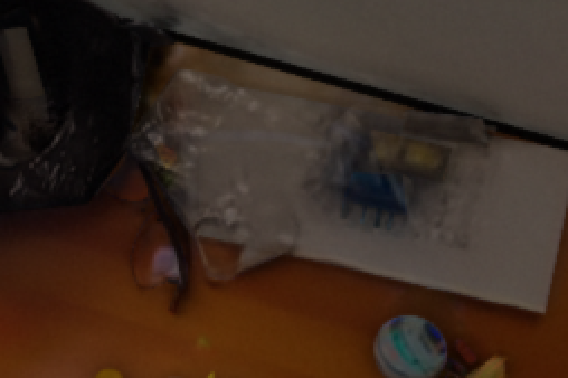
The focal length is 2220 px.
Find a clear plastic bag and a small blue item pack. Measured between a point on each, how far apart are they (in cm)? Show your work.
Clear plastic bag: at (271, 155), depth ≈ 177.3 cm
Small blue item pack: at (387, 184), depth ≈ 175.4 cm
Difference in the image plane ≈ 9.2 cm
Depth difference = 177.3 - 175.4 = 1.9 cm
Total distance = sqrt(difference in the image plane^2 + depth difference^2) = sqrt(9.2^2 + 1.9^2) = 9.4 cm
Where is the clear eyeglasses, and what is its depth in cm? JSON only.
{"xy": [157, 260], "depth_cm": 178.1}
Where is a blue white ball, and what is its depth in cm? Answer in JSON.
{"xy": [414, 356], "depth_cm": 170.9}
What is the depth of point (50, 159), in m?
1.75
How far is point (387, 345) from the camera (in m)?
1.72
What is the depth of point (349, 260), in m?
1.76
